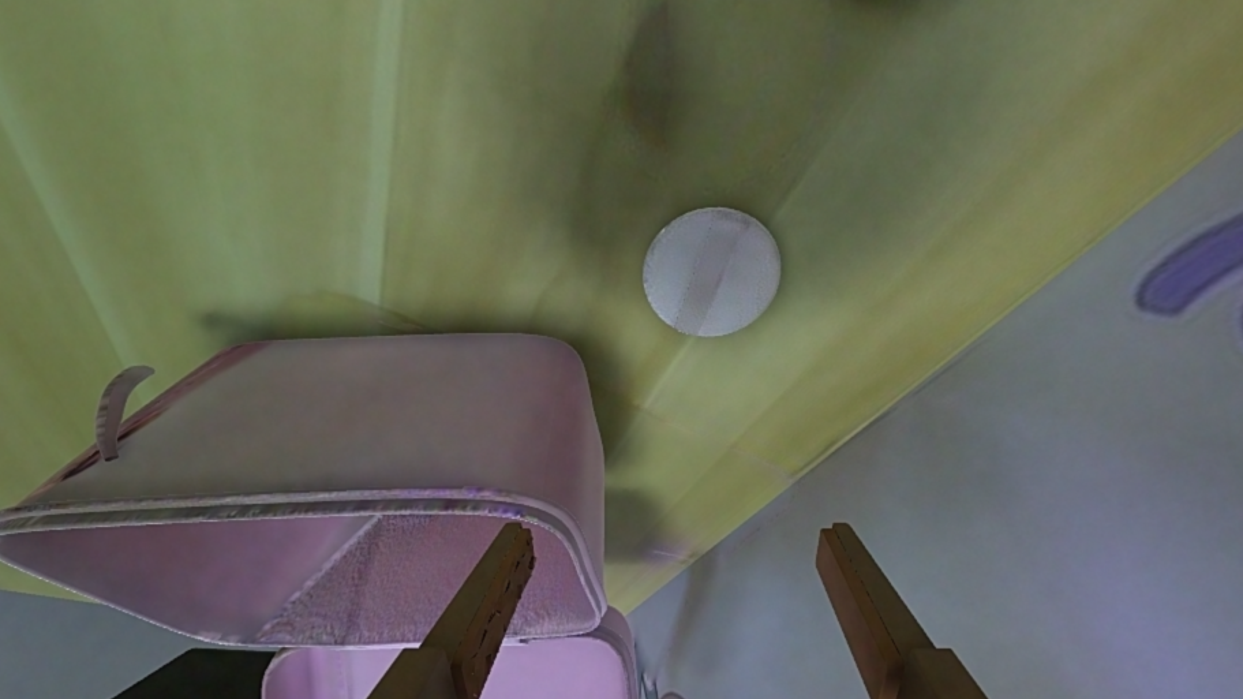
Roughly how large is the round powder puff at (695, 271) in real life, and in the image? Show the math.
Physical size ≈ 5.6 cm
Opposite edges: (642, 271), (780, 271)
Apparent size = 780 − 642 = 138 px
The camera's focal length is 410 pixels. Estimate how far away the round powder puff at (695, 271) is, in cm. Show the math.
Distance = focal length × physical size / apparent size = 410 × 5.6 / 138 = 16.6 cm
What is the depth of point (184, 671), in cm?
27.2
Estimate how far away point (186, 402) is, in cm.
15.6
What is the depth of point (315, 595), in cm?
20.9
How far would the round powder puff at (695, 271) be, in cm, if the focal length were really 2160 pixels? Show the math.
Distance = focal length × physical size / apparent size = 2160 × 5.6 / 138 = 87.7 cm
